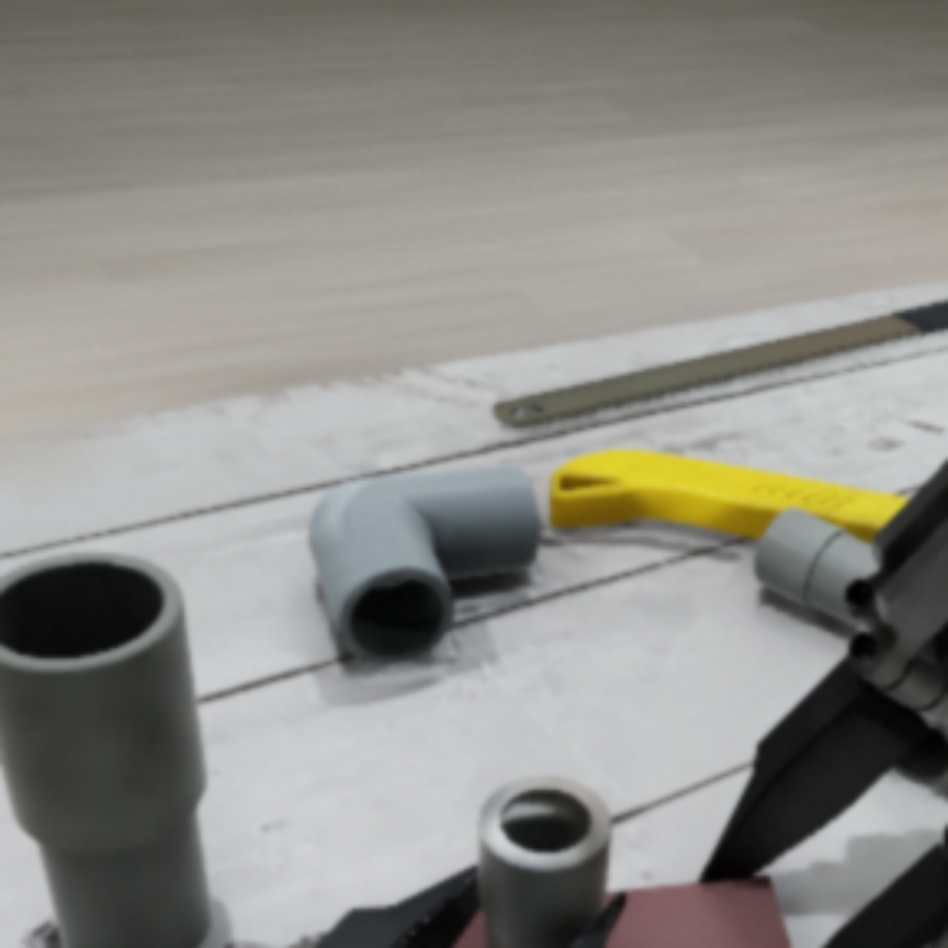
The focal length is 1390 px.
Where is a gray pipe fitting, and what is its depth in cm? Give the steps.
Pixel: (571, 834)
Edge pixels: (478, 895), (604, 895)
Apparent size = 604 - 478 = 126 px
Actual size ≈ 2.2 cm
Distance = focal length × actual size / apparent size = 1390 × 2.2 / 126 = 24.3 cm
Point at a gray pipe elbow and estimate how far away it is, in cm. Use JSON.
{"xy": [482, 521], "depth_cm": 36.7}
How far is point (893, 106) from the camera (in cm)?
160.3
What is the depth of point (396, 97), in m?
1.49
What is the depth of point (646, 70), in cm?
165.1
